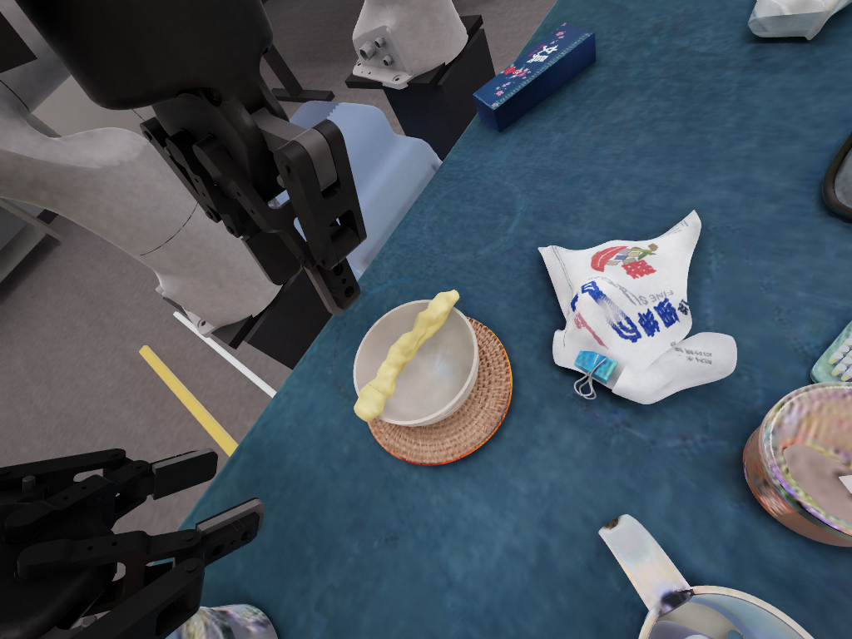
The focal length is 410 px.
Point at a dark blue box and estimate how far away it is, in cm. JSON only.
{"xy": [512, 91], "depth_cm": 52.8}
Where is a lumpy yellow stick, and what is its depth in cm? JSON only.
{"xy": [425, 319], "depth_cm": 35.4}
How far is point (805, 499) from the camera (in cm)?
22.3
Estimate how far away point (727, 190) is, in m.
0.395
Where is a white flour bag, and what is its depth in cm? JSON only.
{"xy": [646, 320], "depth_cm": 32.2}
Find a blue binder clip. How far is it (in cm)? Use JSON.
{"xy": [594, 368], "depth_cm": 32.6}
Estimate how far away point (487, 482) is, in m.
0.350
